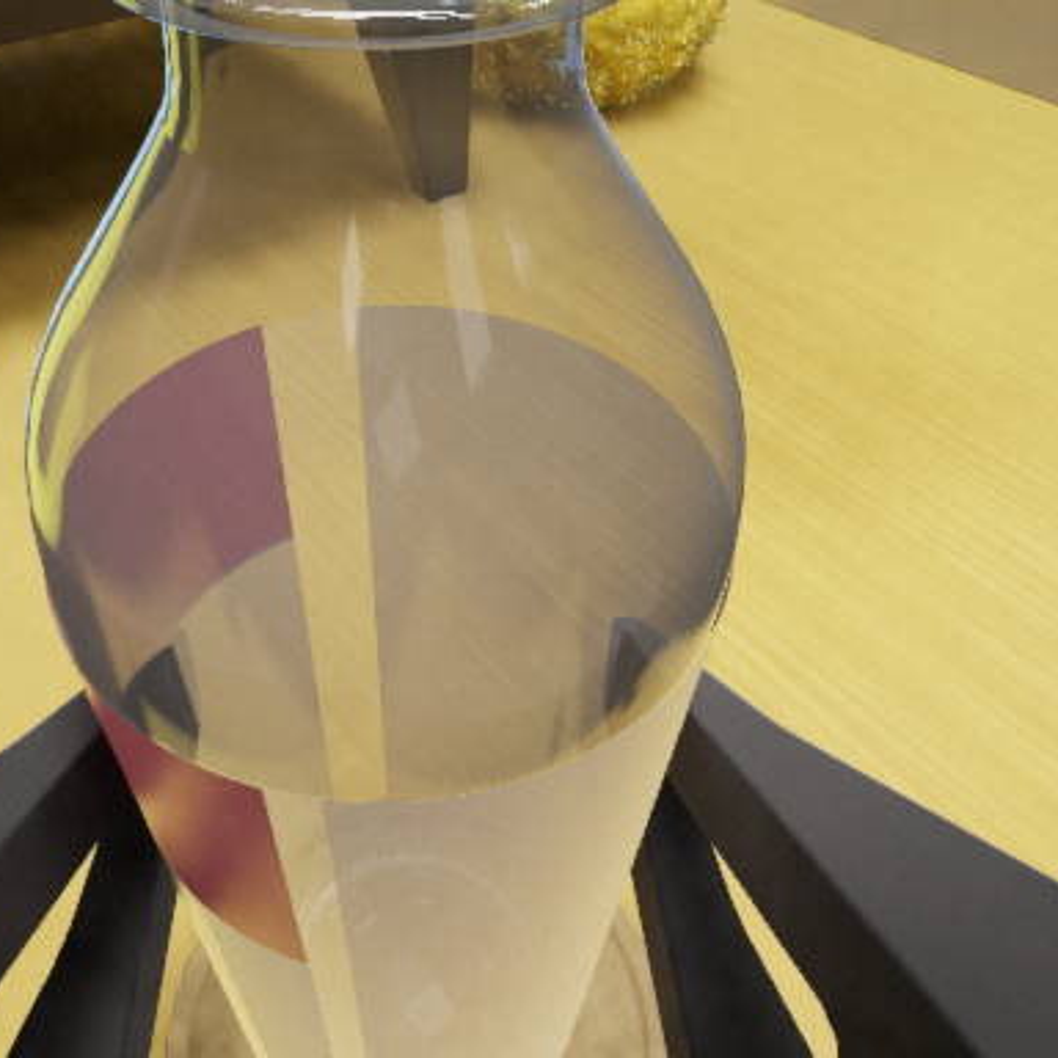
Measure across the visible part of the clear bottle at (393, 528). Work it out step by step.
True size ≈ 4.4 cm
Opposite edges: (33, 528), (738, 528)
Size in the image = 738 − 33 = 705 px
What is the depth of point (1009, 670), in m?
0.23
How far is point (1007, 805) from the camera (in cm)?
20.8
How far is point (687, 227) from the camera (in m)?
0.38
